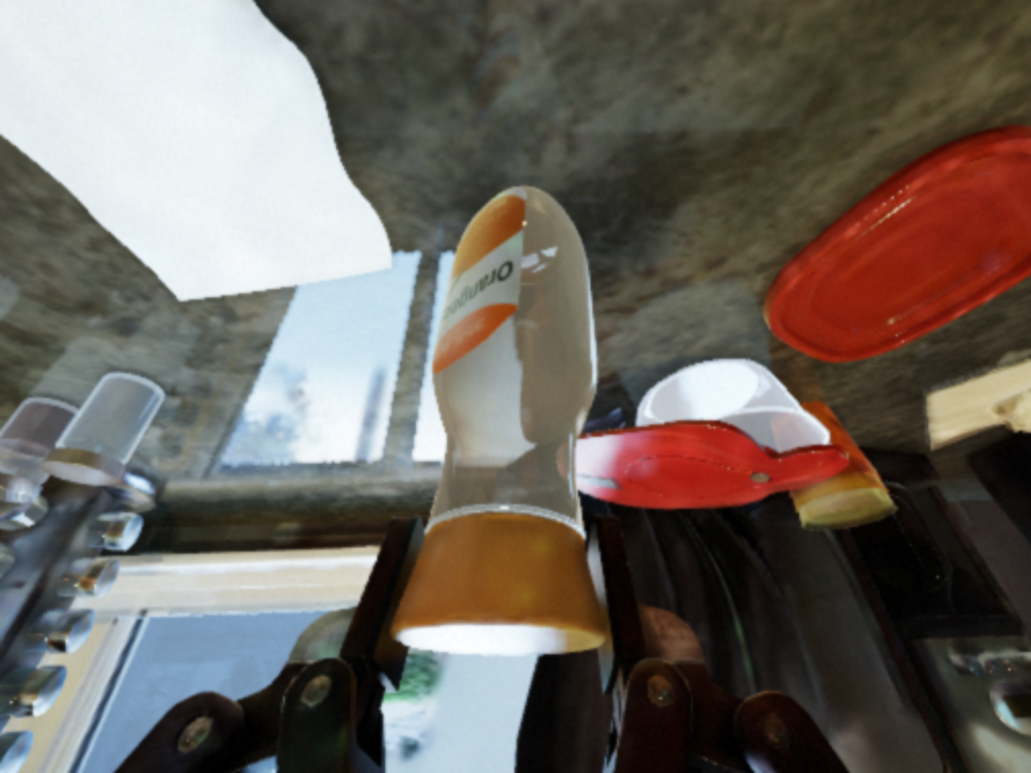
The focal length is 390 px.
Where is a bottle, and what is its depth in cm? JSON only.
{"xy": [492, 390], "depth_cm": 11.2}
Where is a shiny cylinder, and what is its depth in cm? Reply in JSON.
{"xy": [44, 685], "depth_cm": 40.5}
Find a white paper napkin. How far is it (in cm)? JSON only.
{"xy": [232, 183], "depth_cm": 21.3}
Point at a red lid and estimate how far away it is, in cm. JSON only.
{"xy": [923, 259], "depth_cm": 26.6}
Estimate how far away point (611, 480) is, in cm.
37.0
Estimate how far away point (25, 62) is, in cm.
16.9
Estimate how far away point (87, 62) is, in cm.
17.0
